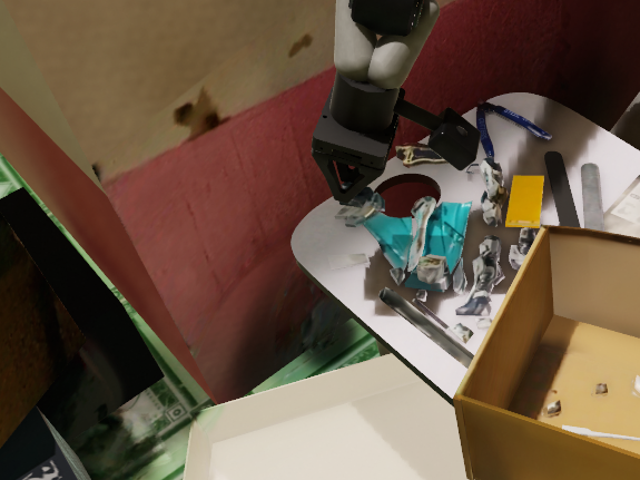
The extra depth of the point at (405, 375) over the point at (358, 189) is 28.3 cm.
The extra depth of the point at (342, 398) over the point at (524, 329) is 37.1 cm.
The extra depth of the point at (549, 173) over the point at (368, 79) is 22.5 cm.
The extra depth of the long black sanding stick seen at (554, 160) over the point at (561, 370) is 20.9 cm.
The distance from the long black sanding stick seen at (554, 160) to the point at (561, 370) is 30.2 cm.
The real-world distance between the point at (524, 329) and the point at (342, 398) is approximately 42.1 cm.
